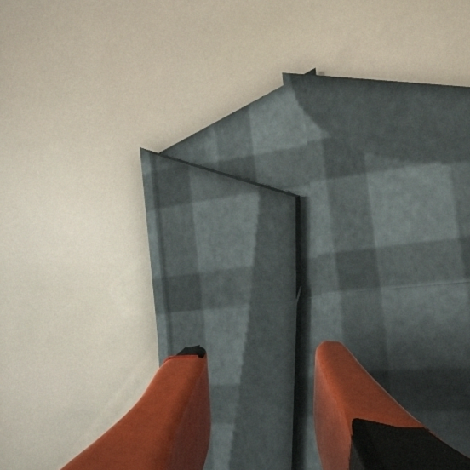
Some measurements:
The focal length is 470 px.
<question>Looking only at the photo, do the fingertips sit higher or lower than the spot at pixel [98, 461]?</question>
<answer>higher</answer>
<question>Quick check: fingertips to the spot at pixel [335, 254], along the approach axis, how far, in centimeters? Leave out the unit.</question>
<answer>4.6</answer>
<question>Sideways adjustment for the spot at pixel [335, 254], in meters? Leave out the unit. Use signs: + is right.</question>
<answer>0.027</answer>
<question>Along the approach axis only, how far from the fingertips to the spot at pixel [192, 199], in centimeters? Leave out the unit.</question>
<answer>6.4</answer>
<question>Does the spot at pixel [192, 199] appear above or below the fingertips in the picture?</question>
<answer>above</answer>
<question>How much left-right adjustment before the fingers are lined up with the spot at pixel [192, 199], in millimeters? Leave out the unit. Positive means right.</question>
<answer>-24</answer>
